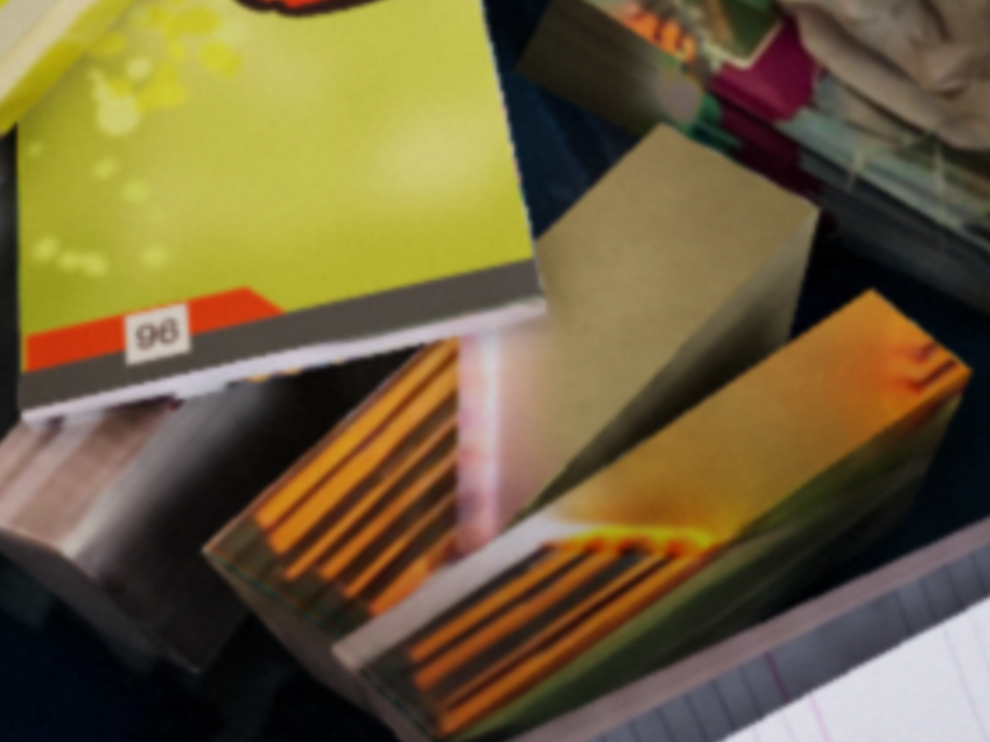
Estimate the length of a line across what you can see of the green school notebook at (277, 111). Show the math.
Actual size ≈ 16.7 cm
Edge pixels: (17, 167), (496, 65)
Size in pixels = √((496 − 17)² + (167 − 65)²) = 490 px
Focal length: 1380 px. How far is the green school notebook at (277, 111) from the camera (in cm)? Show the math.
Depth = focal length × actual size ÷ size in pixels = 1380 × 16.7 ÷ 490 = 47.0 cm
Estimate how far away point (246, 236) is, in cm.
46.5
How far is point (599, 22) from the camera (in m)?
0.652
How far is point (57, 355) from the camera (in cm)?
44.7
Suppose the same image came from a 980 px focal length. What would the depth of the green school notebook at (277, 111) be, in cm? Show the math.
Depth = focal length × actual size ÷ size in pixels = 980 × 16.7 ÷ 490 = 33.4 cm
